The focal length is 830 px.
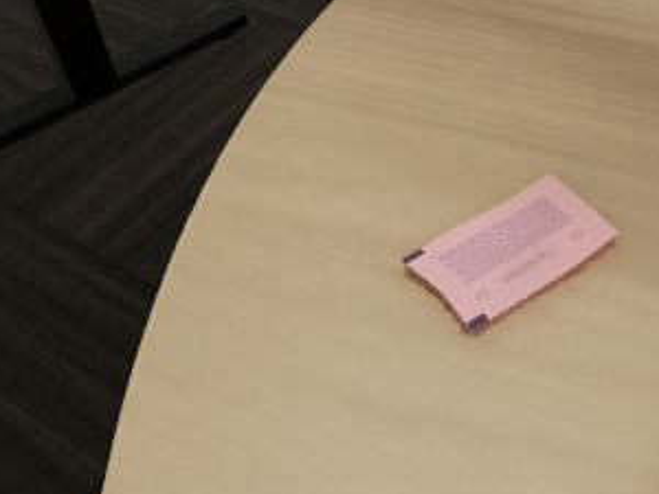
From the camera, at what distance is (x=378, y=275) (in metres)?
0.251

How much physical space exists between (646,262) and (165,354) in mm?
143

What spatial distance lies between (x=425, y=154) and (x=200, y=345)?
0.101 meters

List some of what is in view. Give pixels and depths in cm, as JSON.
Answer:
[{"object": "pink sweetener packet", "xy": [484, 277], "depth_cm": 24.1}]

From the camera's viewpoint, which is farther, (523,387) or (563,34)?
(563,34)

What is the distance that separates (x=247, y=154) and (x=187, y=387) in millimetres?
95

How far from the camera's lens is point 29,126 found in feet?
4.767

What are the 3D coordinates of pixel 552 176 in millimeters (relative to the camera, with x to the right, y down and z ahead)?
(73, -23, 267)

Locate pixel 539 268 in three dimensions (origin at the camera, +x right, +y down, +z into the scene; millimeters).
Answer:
(62, 7, 241)

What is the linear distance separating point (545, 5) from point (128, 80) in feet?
4.199

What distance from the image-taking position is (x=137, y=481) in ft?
0.707

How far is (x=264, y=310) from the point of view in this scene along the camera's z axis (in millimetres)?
247

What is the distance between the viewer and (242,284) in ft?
0.837

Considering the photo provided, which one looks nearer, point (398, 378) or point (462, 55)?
point (398, 378)

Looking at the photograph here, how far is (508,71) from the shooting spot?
12.25 inches

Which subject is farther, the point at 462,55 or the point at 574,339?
the point at 462,55

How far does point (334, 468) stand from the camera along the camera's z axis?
21.0cm

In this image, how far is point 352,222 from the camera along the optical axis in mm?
267
